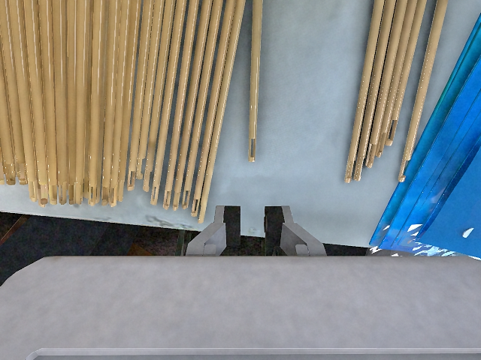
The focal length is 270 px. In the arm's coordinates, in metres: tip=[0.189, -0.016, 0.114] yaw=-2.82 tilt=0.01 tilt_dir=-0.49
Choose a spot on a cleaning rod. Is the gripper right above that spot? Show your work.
Cleaning rod: at (370, 162)
Spot straight below the gripper: (249, 160)
Error right in the picture ~ 0.101 m
Error up in the picture ~ -0.003 m
Picture right, in the arm's axes = (cos(yaw), sin(yaw)) = (cos(-2.82), sin(-2.82)) = (-0.949, -0.316)
Picture up, in the arm's axes = (-sin(yaw), cos(yaw)) = (0.316, -0.949)
Move = error right * picture right + error up * picture up = 0.101 * (-0.949, -0.316) + (-0.003) * (0.316, -0.949) = (-0.097, -0.029) m
Goal = tip + move = (0.189, -0.016) + (-0.097, -0.029) = (0.092, -0.045) m
Distance to move = sqrt((-0.097)**2 + (-0.029)**2) = 0.101 m
Lined up (within 0.02 m)? 0.101 >= 0.02, so no
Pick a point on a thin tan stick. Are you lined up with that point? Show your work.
Thin tan stick: at (255, 30)
Spot straight below the gripper: (249, 160)
Error right in the picture ~ 0.002 m
Error up in the picture ~ 0.095 m
Picture right, in the arm's axes = (cos(yaw), sin(yaw)) = (cos(-2.82), sin(-2.82)) = (-0.949, -0.316)
Picture up, in the arm's axes = (-sin(yaw), cos(yaw)) = (0.316, -0.949)
Move = error right * picture right + error up * picture up = 0.002 * (-0.949, -0.316) + 0.095 * (0.316, -0.949) = (0.028, -0.091) m
Goal = tip + move = (0.189, -0.016) + (0.028, -0.091) = (0.217, -0.107) m
Distance to move = sqrt(0.028**2 + (-0.091)**2) = 0.095 m
Lined up (within 0.02 m)? 0.095 >= 0.02, so no
